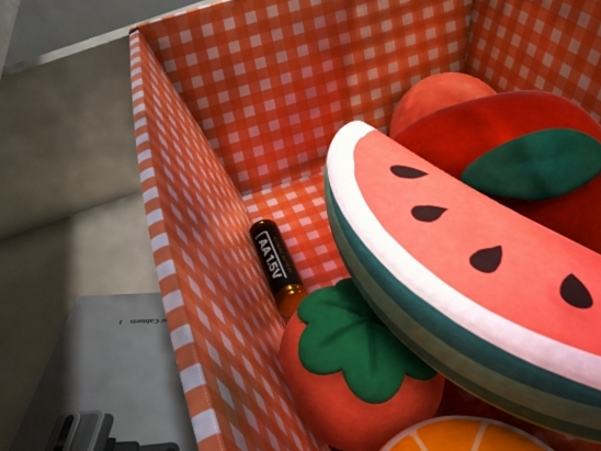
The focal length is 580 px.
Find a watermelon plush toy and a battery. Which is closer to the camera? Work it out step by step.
Watermelon plush toy: at (555, 352), depth ≈ 12.3 cm
Battery: at (272, 258), depth ≈ 24.7 cm
Depths: 12.3 < 24.7
Answer: watermelon plush toy
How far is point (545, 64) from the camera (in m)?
0.24
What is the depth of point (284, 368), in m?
0.18
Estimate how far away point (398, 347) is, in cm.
16.4
